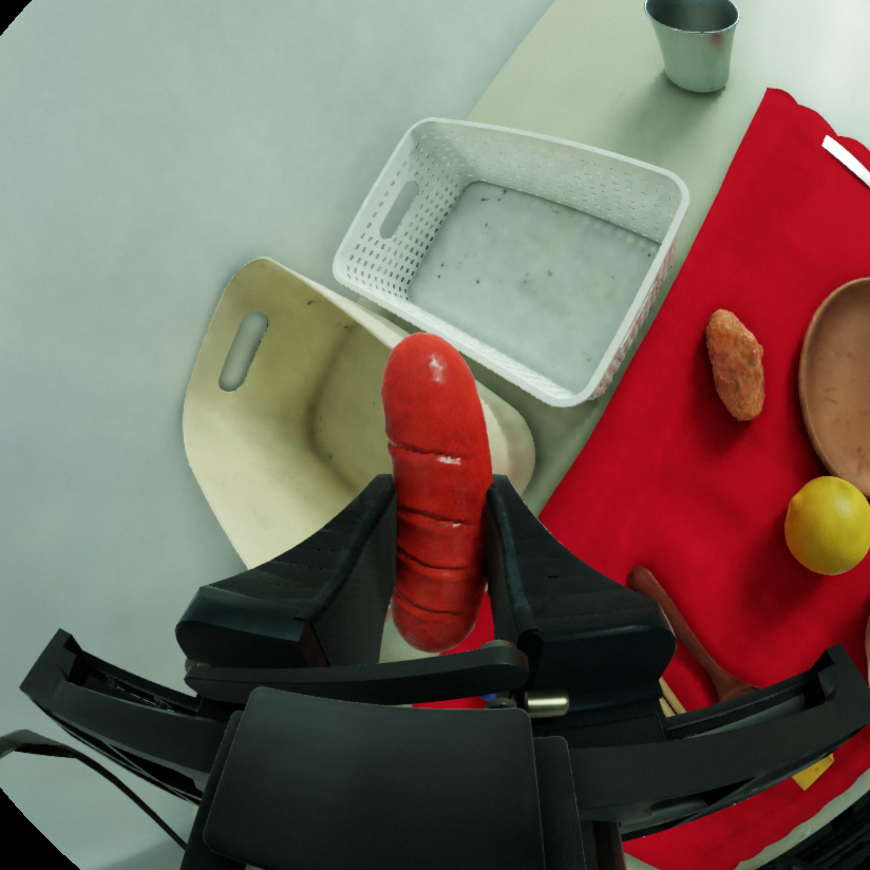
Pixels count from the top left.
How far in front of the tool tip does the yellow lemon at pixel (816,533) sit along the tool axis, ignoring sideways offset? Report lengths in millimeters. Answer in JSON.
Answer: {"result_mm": 26}
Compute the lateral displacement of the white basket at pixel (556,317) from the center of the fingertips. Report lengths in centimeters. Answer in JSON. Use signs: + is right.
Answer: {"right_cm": 7.4}
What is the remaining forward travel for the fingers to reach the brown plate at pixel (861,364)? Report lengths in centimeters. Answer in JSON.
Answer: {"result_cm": 8.4}
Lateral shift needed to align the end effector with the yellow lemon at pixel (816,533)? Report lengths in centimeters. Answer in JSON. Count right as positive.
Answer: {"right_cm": 20.1}
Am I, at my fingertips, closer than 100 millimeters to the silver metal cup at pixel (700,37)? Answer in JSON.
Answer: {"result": false}
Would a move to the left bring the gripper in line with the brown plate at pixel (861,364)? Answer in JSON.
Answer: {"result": false}
